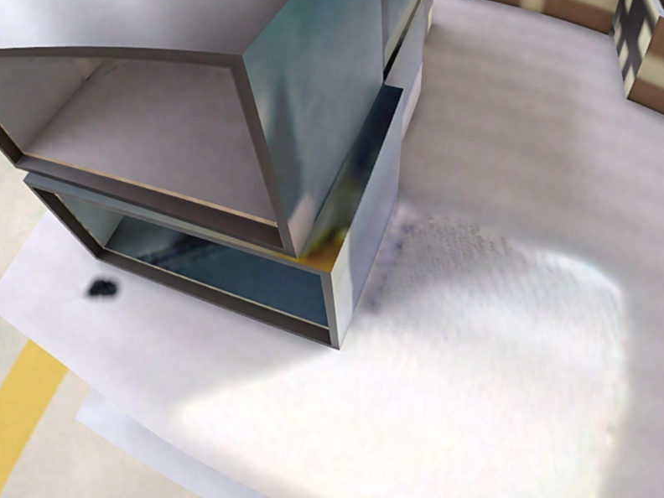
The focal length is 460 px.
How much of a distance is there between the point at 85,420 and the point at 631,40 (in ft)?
2.341

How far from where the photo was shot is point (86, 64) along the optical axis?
0.916 feet

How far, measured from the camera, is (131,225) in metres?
0.346

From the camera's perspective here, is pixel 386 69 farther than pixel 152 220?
Yes

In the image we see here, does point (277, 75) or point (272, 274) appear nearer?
point (277, 75)

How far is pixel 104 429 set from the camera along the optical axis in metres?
0.382

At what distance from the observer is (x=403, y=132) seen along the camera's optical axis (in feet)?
1.243

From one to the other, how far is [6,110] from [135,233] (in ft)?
0.481

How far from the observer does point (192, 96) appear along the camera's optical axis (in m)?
0.257

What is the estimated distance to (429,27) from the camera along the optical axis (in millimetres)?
473

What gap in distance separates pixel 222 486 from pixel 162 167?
11.00 inches

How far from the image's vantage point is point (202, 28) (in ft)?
0.397

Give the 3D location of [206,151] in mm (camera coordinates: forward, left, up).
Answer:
(231, 65, 52)

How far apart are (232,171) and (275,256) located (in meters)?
0.051

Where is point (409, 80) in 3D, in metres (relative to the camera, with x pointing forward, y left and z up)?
(0.344, -0.065, 0.134)

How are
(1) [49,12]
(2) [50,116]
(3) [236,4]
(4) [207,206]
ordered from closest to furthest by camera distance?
(3) [236,4] → (1) [49,12] → (4) [207,206] → (2) [50,116]

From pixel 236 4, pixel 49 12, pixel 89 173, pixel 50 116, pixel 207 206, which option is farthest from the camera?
pixel 50 116

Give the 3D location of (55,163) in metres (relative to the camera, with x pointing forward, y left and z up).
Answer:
(0.245, 0.171, 0.056)

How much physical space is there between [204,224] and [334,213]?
0.063 m

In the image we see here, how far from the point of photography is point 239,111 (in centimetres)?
24.5

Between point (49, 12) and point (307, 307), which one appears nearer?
point (49, 12)

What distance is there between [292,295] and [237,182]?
0.111 m

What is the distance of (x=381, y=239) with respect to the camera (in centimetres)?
33.2
